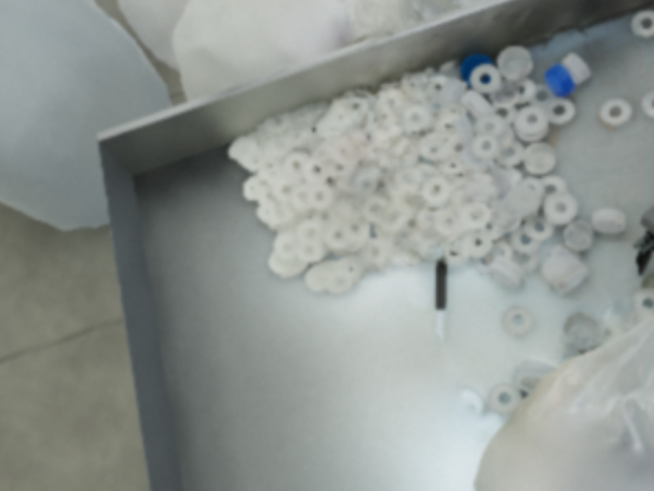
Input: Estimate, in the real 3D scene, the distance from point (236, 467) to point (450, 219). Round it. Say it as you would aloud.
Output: Fifty-eight centimetres.
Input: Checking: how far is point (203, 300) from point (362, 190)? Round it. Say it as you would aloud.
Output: Thirty-six centimetres.
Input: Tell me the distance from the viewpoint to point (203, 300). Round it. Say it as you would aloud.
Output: Two hundred forty centimetres.
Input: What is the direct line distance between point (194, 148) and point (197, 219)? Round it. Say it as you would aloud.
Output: Fourteen centimetres.
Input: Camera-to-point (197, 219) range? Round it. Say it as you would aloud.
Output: Two hundred forty-seven centimetres.
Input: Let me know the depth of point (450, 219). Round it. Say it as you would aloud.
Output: Two hundred thirty centimetres.
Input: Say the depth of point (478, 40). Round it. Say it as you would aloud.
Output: Two hundred thirty-eight centimetres.
